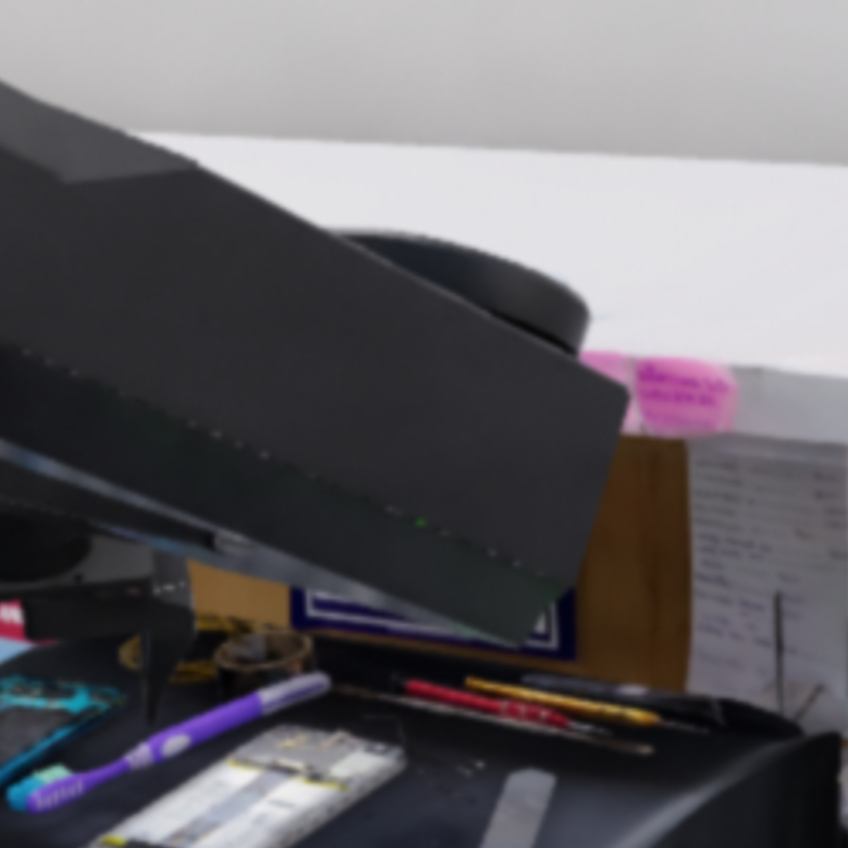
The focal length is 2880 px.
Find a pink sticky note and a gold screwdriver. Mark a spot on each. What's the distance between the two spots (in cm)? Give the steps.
Pink sticky note: at (665, 413), depth ≈ 115.7 cm
Gold screwdriver: at (604, 713), depth ≈ 127.2 cm
Difference in the image plane ≈ 13.8 cm
Depth difference = 127.2 - 115.7 = 11.5 cm
Straight-line distance = √(difference in the image plane² + depth difference²) = √(13.8² + 11.5²) = 18.0 cm
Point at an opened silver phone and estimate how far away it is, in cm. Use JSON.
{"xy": [199, 815], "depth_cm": 120.7}
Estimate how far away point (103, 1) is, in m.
1.782
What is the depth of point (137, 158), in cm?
73.5
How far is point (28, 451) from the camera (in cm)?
74.6
